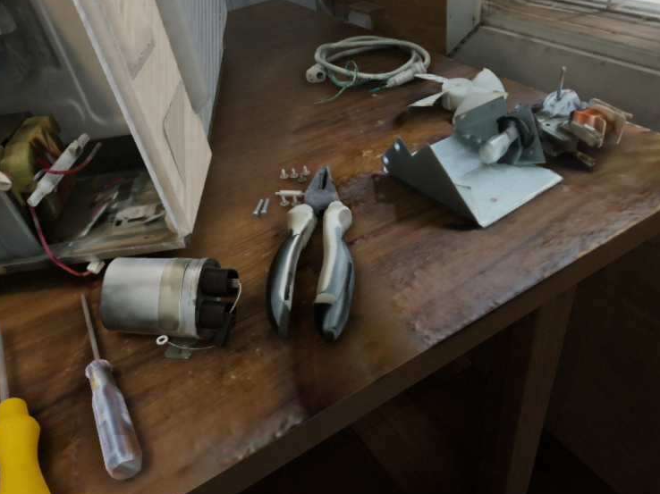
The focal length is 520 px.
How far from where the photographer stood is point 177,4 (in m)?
0.437

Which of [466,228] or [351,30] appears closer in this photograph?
[466,228]

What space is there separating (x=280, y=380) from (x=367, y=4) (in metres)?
0.875

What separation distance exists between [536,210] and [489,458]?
525mm

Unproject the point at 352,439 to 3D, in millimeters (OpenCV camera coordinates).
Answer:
(51, 422, 1121)

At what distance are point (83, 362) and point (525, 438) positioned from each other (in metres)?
0.604

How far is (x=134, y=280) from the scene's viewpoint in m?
0.356

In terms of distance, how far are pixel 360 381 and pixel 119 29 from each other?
0.862 ft

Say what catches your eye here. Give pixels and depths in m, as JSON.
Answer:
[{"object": "gray metal bracket", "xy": [493, 141], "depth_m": 0.452}, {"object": "pliers", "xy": [336, 306], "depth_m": 0.342}, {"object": "white fan blade", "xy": [477, 91], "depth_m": 0.559}, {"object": "fan motor", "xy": [569, 118], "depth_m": 0.474}, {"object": "silver capacitor", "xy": [137, 286], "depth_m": 0.354}, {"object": "clear handled screwdriver", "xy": [118, 464], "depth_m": 0.273}]

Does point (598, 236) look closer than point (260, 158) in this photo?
Yes

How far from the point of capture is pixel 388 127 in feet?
1.885

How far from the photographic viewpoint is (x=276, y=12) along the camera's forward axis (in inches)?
39.06

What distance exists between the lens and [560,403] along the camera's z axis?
0.992 metres

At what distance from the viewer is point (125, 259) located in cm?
36.9

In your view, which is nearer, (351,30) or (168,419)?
(168,419)

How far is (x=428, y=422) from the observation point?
3.693 ft

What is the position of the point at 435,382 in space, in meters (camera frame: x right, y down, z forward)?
(0.250, 0.320, 1.208)

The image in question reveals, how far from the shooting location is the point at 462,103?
56.6 cm
